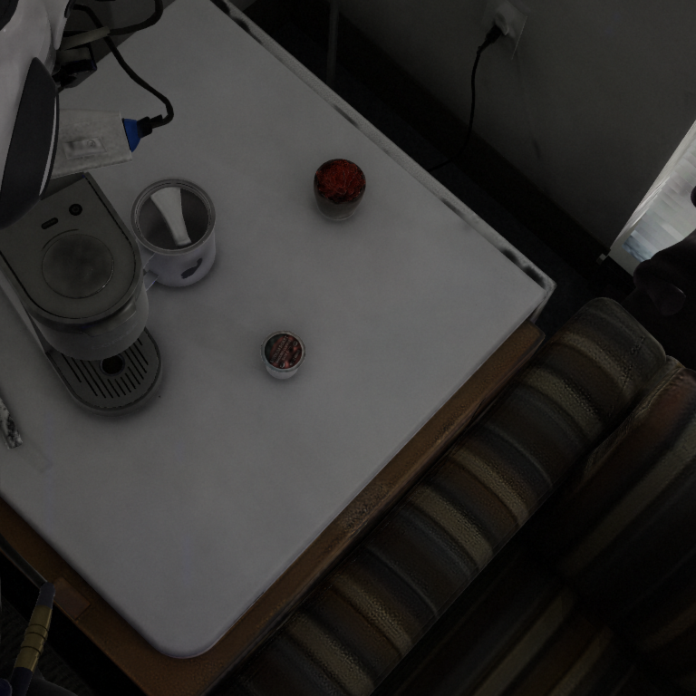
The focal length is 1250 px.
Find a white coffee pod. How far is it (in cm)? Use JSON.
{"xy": [286, 357], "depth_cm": 138.9}
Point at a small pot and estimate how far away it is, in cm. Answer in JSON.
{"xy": [339, 176], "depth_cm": 145.3}
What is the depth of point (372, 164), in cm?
153.1
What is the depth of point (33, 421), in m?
1.377
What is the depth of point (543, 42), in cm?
184.2
